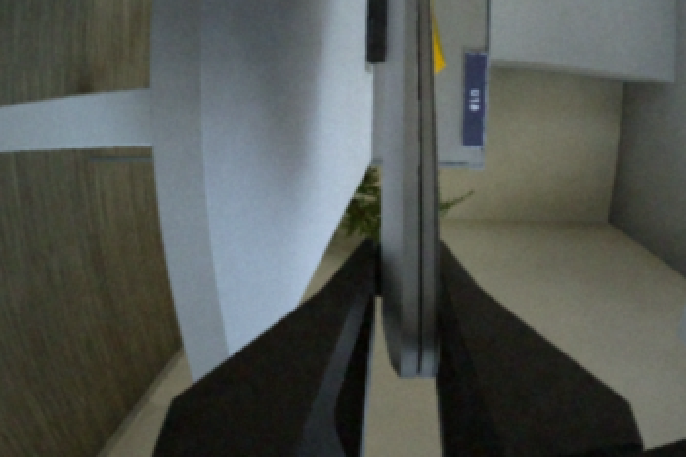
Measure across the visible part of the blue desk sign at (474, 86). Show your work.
Actual span ≈ 22.3 cm
Edge pixels: (472, 147), (476, 52)
Span in the image = √((476 − 472)² + (147 − 52)²) = 95 px
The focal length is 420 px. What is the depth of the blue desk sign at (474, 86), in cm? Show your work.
Distance from the camera = focal length × actual span / span in the image = 420 × 22.3 / 95 = 98.6 cm
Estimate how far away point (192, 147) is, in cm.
14.6
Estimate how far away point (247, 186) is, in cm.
19.4
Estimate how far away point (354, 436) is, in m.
0.085
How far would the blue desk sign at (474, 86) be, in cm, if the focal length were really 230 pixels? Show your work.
Distance from the camera = focal length × actual span / span in the image = 230 × 22.3 / 95 = 54.0 cm
